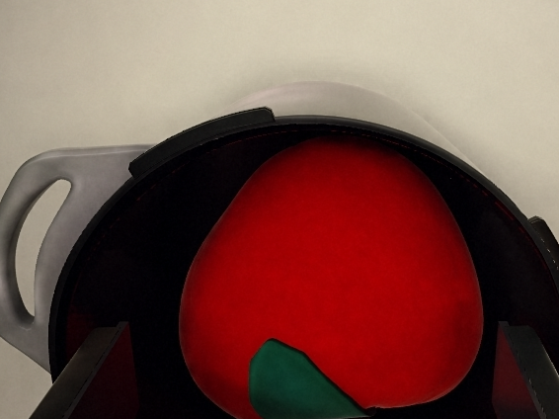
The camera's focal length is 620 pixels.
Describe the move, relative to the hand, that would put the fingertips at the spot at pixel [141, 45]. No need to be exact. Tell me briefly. 6 cm to the left, 6 cm up and 9 cm forward.
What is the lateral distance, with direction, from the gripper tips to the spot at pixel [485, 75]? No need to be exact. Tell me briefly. Just about 5 cm to the right.
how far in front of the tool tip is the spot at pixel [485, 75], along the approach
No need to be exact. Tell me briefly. Around 7 cm forward.
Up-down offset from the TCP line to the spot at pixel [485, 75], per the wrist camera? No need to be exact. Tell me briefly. Roughly 5 cm up.
